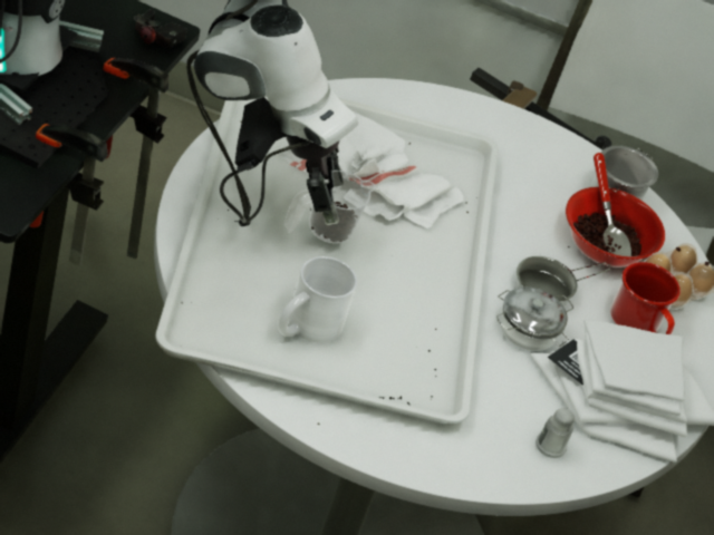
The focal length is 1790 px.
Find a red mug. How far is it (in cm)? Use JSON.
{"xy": [630, 305], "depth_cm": 270.4}
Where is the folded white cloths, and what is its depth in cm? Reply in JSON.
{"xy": [636, 349], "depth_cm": 261.5}
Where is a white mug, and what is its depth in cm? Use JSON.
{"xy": [306, 313], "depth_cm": 253.1}
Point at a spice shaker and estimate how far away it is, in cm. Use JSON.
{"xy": [552, 441], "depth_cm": 249.8}
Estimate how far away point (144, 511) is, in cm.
318.6
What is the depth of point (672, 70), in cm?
346.8
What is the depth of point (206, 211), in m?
2.706
